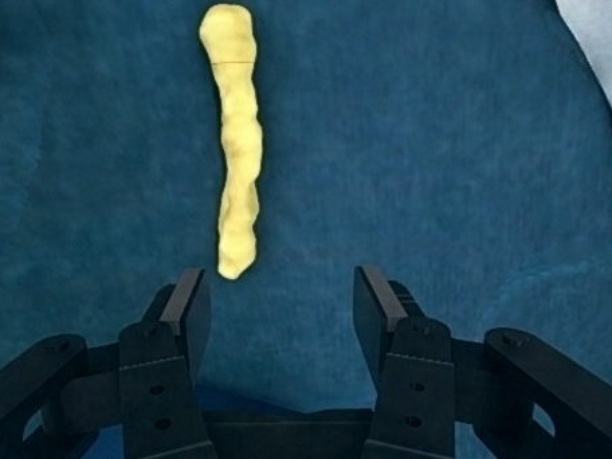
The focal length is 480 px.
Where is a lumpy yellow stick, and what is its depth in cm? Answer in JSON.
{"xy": [235, 255], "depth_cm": 25.2}
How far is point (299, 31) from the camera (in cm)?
23.9
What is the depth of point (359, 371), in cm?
29.5
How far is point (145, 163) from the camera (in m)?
0.247
